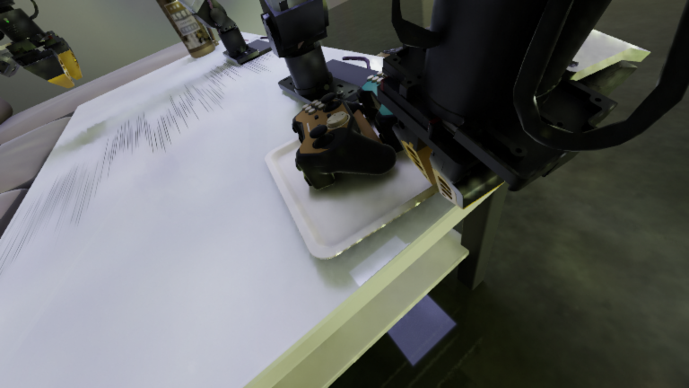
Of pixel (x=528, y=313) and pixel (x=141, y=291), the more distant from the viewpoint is pixel (x=528, y=313).
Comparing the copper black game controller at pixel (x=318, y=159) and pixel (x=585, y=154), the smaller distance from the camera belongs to the copper black game controller at pixel (x=318, y=159).
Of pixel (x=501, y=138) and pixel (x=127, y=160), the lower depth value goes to pixel (x=501, y=138).
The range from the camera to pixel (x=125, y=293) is 10 in.
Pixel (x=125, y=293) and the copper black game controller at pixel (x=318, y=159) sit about 9 in from each other.
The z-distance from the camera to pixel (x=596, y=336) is 20 in.
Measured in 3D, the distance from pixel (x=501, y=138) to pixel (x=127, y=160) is 24 in.
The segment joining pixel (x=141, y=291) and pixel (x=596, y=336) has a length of 30 in.
